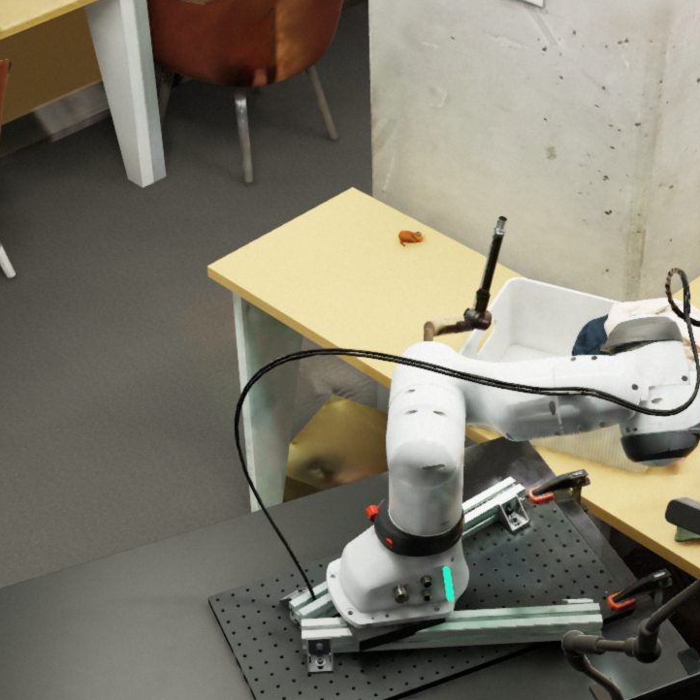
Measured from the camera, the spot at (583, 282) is 3.14 m away.
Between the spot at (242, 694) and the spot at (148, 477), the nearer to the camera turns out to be the spot at (242, 694).
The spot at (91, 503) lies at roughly 3.79 m from the camera.
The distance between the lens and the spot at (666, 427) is 2.11 m.
